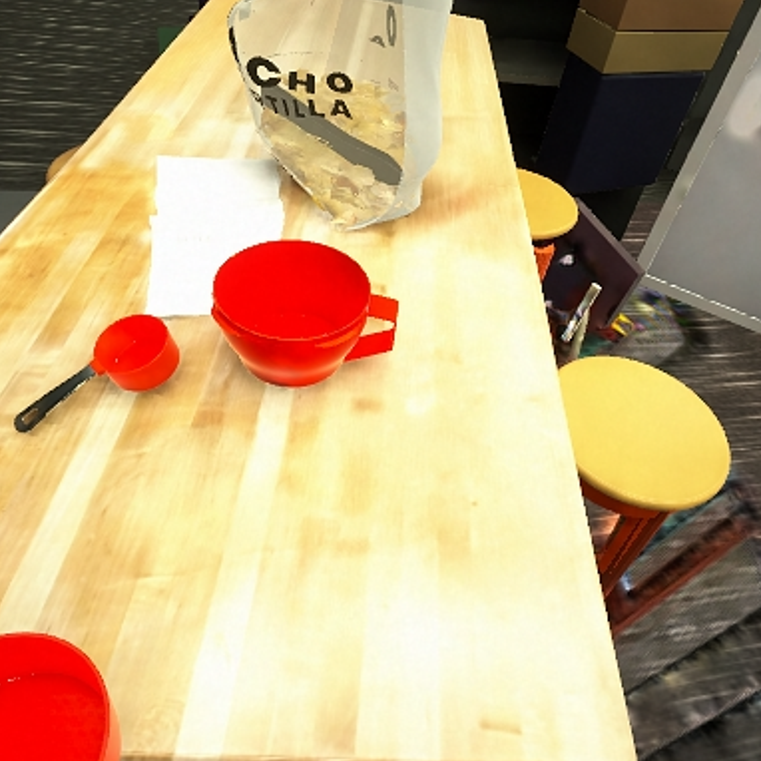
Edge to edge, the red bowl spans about 14.0 centimetres.
